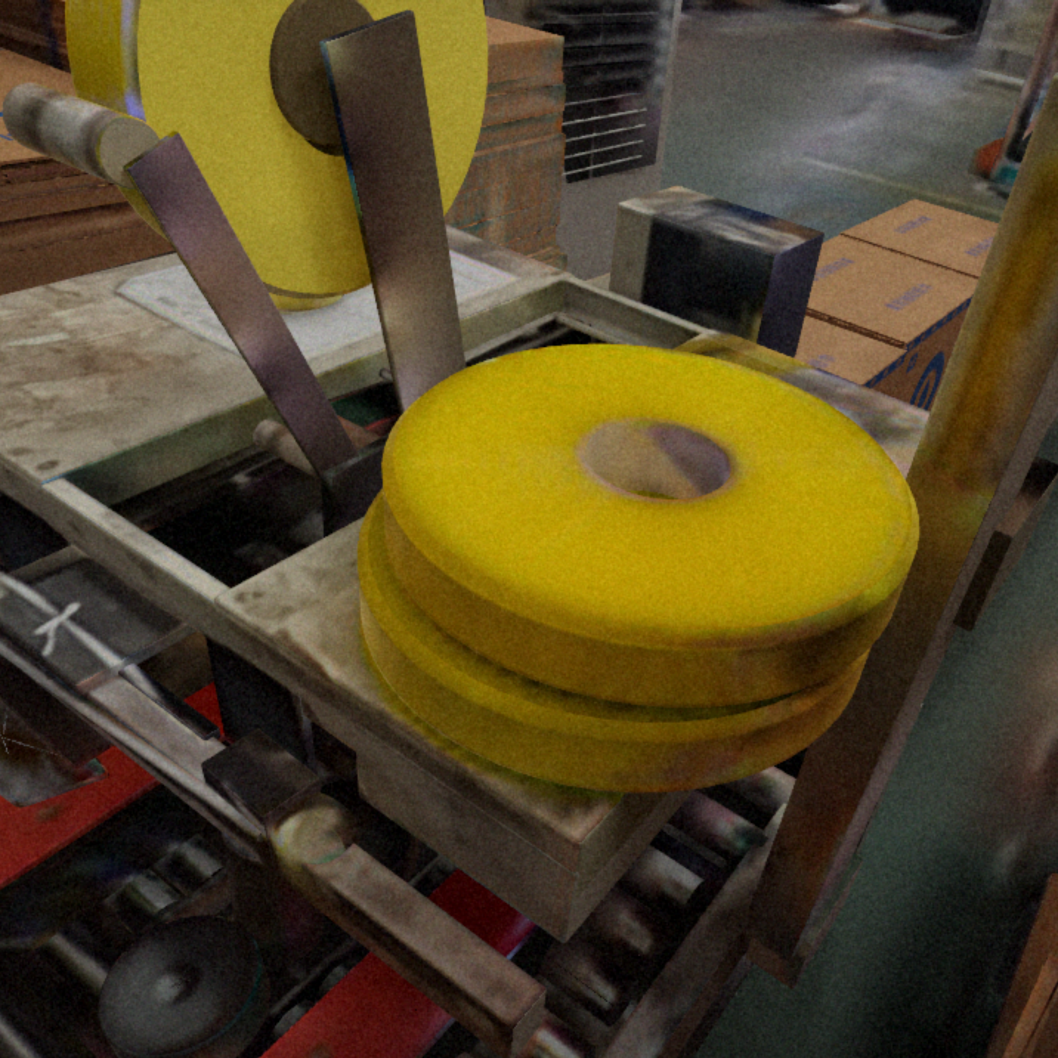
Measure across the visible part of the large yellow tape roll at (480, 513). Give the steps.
Real size ≈ 26.2 cm
Edge pixels: (382, 482), (910, 570)
Size in pixels = √((910 - 382)² + (570 - 482)²) = 535 px
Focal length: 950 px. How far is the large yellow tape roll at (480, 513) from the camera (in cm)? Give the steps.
Distance = focal length × real size / size in pixels = 950 × 26.2 / 535 = 46.5 cm
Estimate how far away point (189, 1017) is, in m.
0.50
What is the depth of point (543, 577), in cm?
42.5
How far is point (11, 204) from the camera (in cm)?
101.0
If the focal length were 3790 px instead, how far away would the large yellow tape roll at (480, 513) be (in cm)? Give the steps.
Distance = focal length × real size / size in pixels = 3790 × 26.2 / 535 = 185.6 cm
